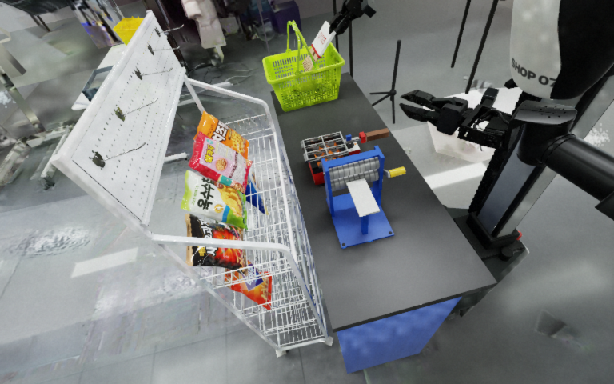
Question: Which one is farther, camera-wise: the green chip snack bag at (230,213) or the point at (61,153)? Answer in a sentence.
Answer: For the green chip snack bag at (230,213) versus the point at (61,153), the deeper object is the green chip snack bag at (230,213).

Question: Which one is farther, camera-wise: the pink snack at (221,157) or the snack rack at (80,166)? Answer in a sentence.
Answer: For the pink snack at (221,157) versus the snack rack at (80,166), the deeper object is the pink snack.

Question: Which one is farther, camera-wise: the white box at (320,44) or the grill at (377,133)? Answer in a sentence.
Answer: For the white box at (320,44) versus the grill at (377,133), the deeper object is the white box.

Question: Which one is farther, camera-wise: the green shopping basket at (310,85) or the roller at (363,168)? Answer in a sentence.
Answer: For the green shopping basket at (310,85) versus the roller at (363,168), the deeper object is the green shopping basket.

